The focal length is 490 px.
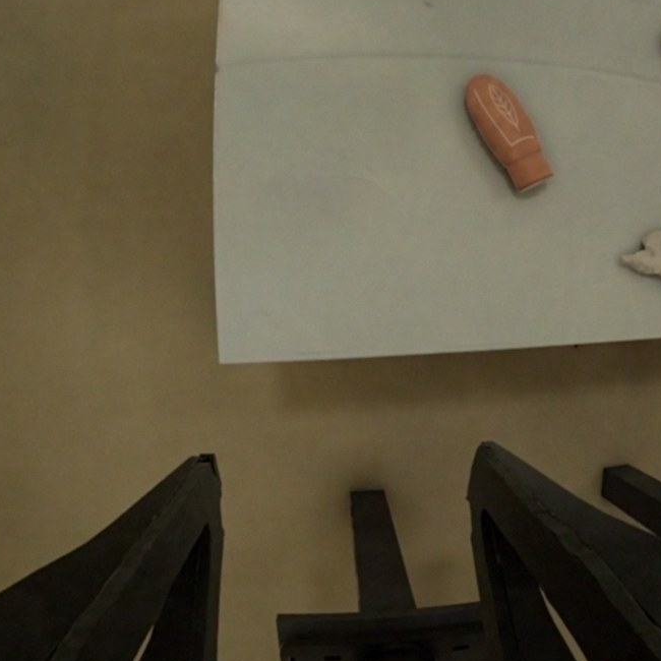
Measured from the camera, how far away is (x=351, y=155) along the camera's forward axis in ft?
1.221

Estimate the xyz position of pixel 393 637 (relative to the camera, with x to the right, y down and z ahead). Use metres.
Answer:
(0.051, 0.261, 0.361)

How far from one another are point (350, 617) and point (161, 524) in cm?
39.8

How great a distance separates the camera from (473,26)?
366 millimetres

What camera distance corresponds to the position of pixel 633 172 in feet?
1.214

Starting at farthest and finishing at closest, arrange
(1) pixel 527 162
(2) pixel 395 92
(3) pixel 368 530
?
1. (3) pixel 368 530
2. (2) pixel 395 92
3. (1) pixel 527 162

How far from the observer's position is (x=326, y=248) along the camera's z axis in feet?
1.231

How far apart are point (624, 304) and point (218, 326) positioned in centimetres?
34.4

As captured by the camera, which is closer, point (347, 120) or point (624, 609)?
point (624, 609)

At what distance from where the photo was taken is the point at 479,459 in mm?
88

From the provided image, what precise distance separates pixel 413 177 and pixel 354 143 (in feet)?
0.177

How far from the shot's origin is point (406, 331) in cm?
37.7

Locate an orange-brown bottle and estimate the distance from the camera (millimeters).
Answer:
(519, 138), 342 millimeters

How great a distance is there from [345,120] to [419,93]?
67 millimetres

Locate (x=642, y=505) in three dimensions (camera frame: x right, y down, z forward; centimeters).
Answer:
(49.0, 27.8, 63.7)

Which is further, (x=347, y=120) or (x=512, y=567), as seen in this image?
(x=347, y=120)

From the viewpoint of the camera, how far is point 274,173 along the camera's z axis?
373 millimetres

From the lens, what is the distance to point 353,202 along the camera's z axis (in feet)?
1.226
